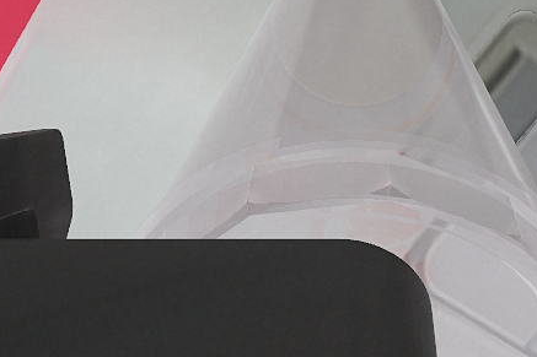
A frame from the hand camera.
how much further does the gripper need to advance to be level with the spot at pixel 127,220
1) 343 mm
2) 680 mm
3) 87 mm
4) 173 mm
4) 173 mm
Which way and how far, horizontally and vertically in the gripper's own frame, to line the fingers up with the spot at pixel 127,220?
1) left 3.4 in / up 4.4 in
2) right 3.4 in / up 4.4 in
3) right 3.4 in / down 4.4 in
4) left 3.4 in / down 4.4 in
4) left 3.4 in / down 4.4 in
